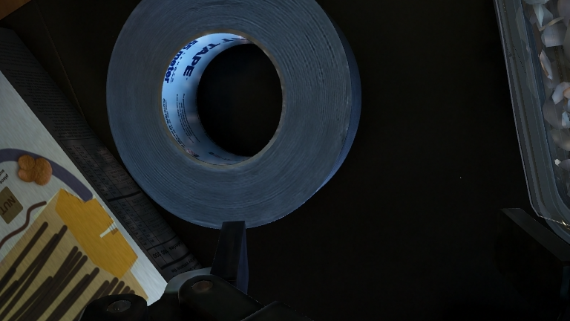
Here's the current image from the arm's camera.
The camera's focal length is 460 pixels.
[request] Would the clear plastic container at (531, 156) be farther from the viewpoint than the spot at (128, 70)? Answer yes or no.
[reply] no
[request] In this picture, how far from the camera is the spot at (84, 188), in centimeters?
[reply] roughly 30.7 cm
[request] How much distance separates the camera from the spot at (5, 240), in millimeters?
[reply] roughly 324 mm
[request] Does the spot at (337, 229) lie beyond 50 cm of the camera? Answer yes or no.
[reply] no
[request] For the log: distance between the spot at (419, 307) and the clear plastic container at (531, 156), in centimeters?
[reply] roughly 13.4 cm
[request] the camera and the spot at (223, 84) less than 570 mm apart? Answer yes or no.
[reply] yes
